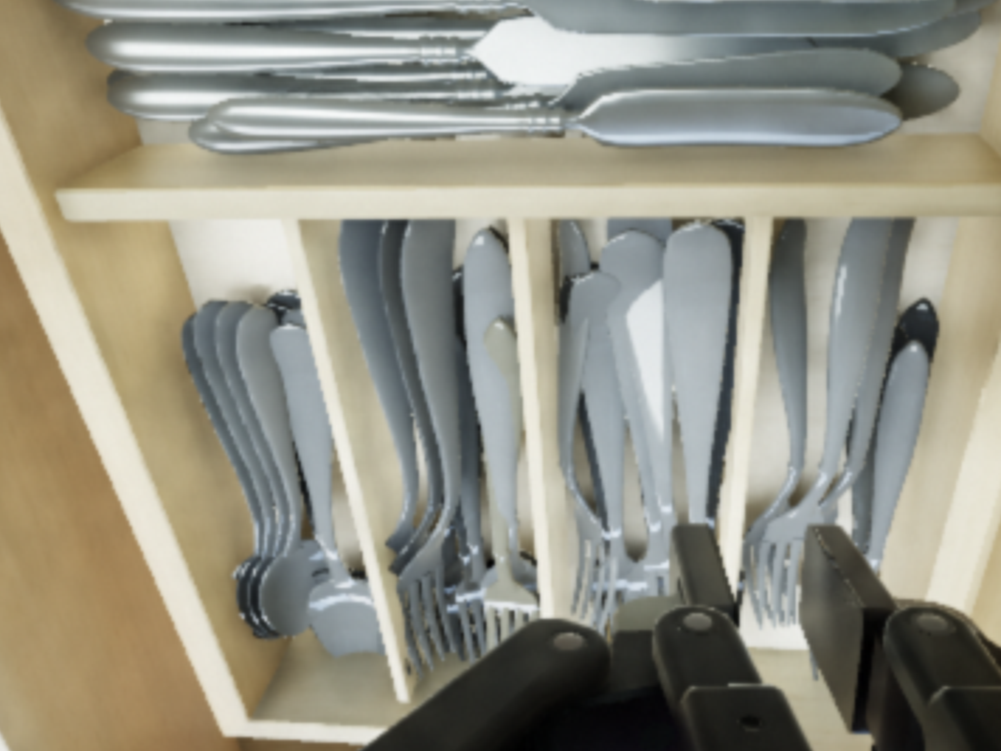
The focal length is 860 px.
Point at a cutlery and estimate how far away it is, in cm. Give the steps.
Pixel: (589, 37)
Edges: (90, 51), (977, 25)
Apparent span = sqrt((977 - 90)^2 + (51 - 25)^2) = 887 px
Actual span: about 24.5 cm
Distance from the camera = focal length * actual span / apparent span = 860 * 24.5 / 887 = 23.8 cm
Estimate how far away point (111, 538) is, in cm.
35.3
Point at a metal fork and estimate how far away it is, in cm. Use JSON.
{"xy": [572, 383], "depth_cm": 29.9}
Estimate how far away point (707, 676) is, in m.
0.109
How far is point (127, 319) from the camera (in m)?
0.277
